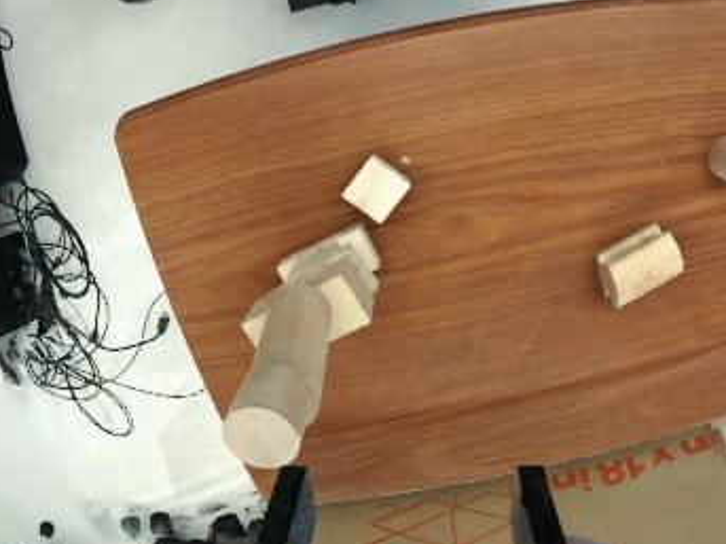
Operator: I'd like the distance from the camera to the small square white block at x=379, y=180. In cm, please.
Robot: 30
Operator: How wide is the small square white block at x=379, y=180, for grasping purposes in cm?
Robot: 3
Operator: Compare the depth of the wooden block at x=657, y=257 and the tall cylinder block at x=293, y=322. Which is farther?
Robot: wooden block
